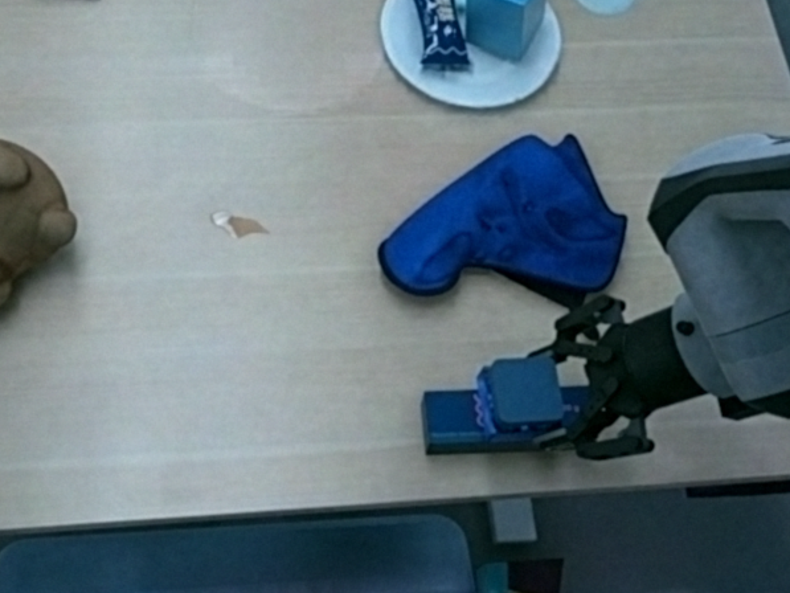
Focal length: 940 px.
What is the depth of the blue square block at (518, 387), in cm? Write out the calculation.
Real span ≈ 7.5 cm
Endpoints: (514, 357), (527, 440)
Span in the image = √((527 - 514)² + (440 - 357)²) = 84 px
Depth = focal length · real span / span in the image = 940 · 7.5 / 84 = 83.9 cm
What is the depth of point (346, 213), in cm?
99.4
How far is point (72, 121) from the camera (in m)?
1.017
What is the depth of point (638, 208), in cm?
101.6
